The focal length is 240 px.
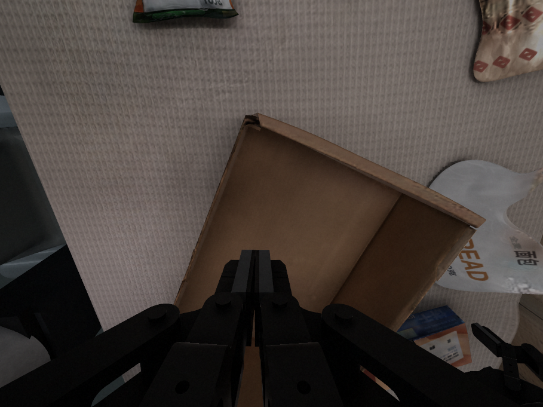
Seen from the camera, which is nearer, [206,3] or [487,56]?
[206,3]

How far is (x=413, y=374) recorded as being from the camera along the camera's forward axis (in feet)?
0.173

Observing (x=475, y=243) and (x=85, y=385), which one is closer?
(x=85, y=385)

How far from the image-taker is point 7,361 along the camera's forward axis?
34.2cm

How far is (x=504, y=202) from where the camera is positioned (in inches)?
12.03

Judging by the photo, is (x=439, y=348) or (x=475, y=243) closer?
(x=475, y=243)

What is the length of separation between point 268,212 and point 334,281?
163 mm

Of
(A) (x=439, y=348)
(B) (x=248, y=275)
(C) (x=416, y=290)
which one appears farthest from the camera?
(A) (x=439, y=348)

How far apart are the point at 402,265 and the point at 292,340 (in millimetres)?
290

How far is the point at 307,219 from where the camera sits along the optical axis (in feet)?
1.143

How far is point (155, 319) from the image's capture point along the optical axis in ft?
0.212

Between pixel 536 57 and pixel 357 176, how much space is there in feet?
0.747

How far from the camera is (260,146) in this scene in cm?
30.8

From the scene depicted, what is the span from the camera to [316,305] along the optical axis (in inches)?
15.97

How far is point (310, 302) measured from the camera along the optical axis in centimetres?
40.3

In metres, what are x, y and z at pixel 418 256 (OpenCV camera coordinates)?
(0.172, 0.061, 0.285)

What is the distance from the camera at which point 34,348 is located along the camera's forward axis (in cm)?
37.3

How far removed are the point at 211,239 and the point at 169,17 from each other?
0.894ft

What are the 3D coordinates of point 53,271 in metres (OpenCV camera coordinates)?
(-0.466, 0.143, 0.491)

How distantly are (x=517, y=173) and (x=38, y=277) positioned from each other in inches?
32.31

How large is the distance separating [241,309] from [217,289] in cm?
2.1

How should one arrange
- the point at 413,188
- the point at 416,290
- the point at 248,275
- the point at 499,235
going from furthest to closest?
the point at 499,235
the point at 416,290
the point at 413,188
the point at 248,275

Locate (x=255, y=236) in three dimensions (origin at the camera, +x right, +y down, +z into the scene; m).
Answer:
(-0.024, 0.049, 0.353)
